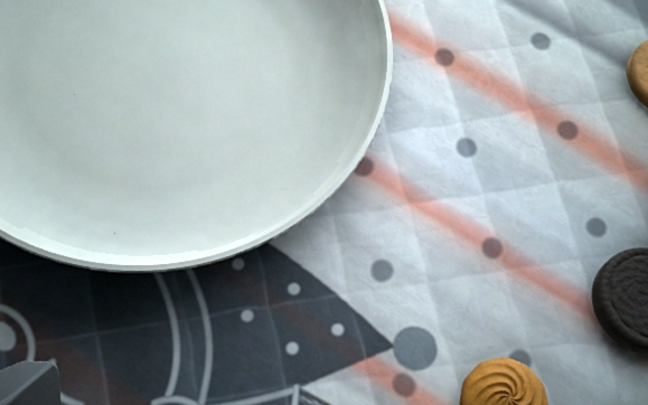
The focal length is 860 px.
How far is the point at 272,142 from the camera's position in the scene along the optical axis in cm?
35.7

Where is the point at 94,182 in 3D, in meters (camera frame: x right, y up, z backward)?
(-0.092, 0.008, -0.345)

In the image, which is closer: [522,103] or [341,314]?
[341,314]

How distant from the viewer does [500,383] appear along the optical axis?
31.8 centimetres

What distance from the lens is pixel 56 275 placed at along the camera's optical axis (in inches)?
13.17

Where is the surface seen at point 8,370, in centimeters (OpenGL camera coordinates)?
(-3.7, -2.0, -10.1)

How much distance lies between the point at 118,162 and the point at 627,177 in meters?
0.214

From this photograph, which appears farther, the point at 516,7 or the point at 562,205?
the point at 516,7

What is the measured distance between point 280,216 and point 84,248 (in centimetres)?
7.4

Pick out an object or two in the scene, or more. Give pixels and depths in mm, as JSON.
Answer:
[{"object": "dark chocolate cookie", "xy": [632, 300], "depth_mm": 337}]

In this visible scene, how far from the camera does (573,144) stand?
37.4 centimetres

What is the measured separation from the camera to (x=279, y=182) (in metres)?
0.346

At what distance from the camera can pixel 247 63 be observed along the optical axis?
1.220ft

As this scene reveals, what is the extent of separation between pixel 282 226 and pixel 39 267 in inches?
3.87

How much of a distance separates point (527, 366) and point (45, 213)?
19.4 centimetres

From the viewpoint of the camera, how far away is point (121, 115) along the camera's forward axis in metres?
0.357

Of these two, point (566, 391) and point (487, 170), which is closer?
point (566, 391)

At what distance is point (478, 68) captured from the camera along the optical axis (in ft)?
1.266
